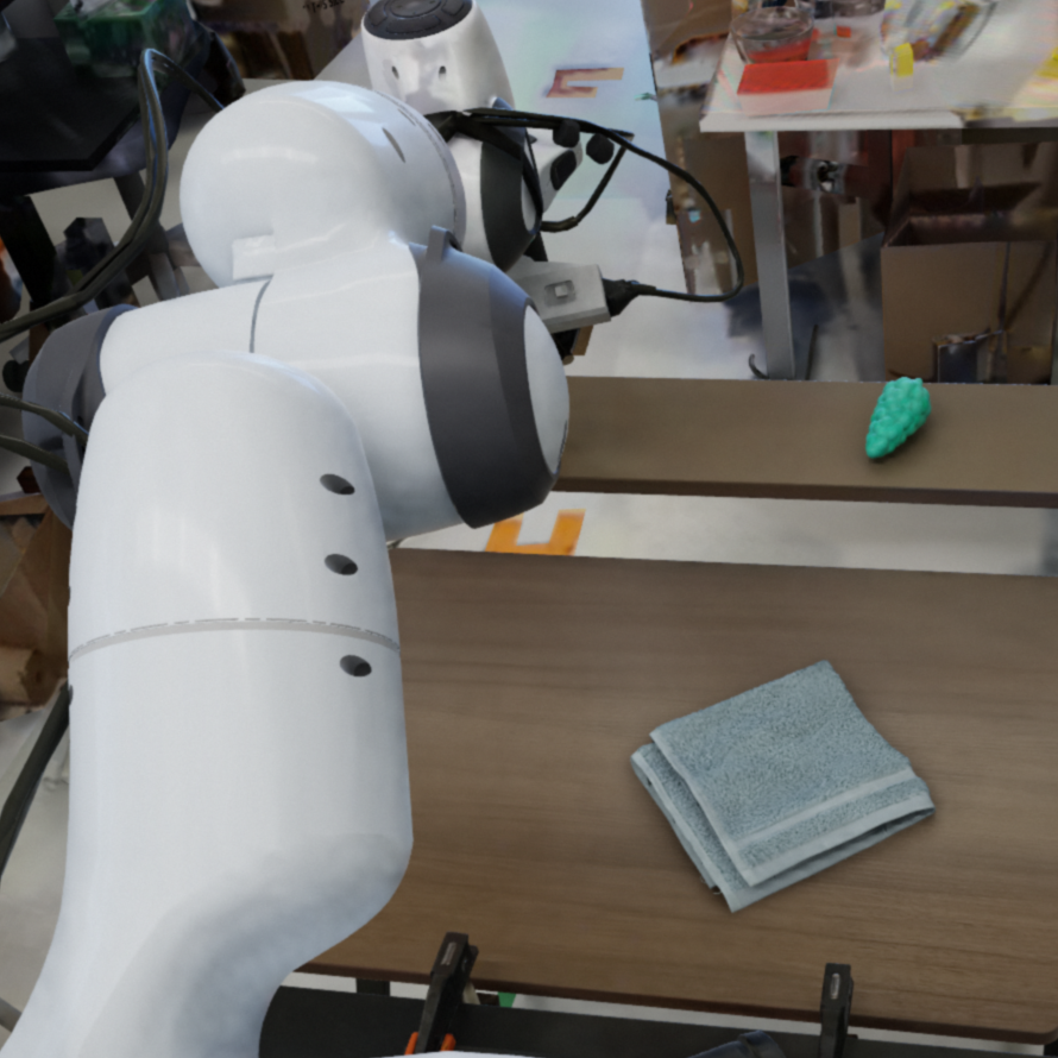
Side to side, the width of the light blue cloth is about 0.176m.
